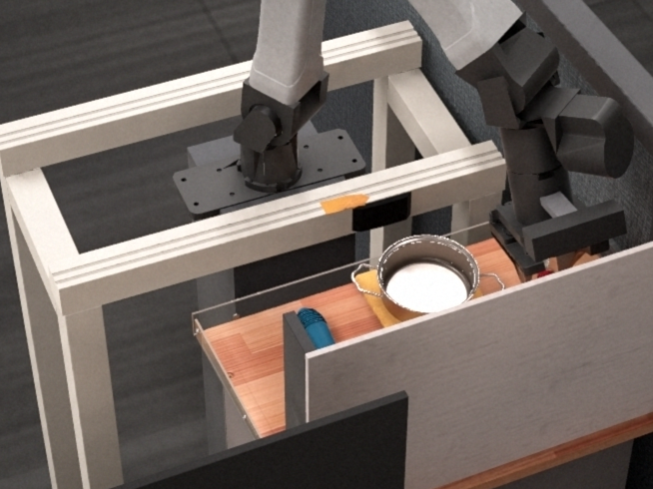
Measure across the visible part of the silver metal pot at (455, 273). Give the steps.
Real span ≈ 11.6 cm
Edge pixels: (364, 293), (474, 257)
Span in the image = √((474 - 364)² + (293 - 257)²) = 116 px
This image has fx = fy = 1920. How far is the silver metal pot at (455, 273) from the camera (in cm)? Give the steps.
Depth = focal length · real span / span in the image = 1920 · 11.6 / 116 = 192.0 cm
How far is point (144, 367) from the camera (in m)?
2.85
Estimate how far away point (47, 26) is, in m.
3.40
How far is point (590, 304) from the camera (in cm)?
165.3
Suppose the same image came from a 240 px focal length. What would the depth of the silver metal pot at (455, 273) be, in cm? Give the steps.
Depth = focal length · real span / span in the image = 240 · 11.6 / 116 = 24.0 cm
